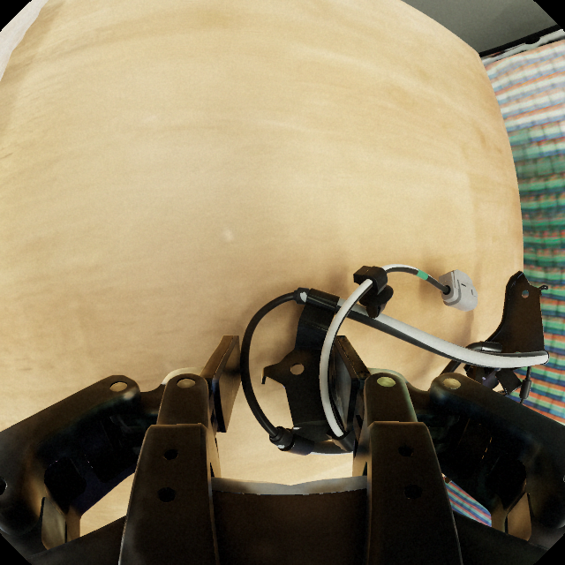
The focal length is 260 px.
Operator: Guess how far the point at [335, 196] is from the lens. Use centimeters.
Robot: The point at [335, 196] sits about 14.1 cm away.
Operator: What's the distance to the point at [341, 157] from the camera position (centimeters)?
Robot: Close to 14.0 cm.
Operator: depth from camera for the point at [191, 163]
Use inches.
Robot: Looks like 4.5 in.
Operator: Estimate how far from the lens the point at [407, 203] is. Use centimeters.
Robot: Around 15.9 cm.
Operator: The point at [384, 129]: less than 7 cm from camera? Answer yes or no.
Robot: no
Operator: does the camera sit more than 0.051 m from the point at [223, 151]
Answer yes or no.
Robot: yes
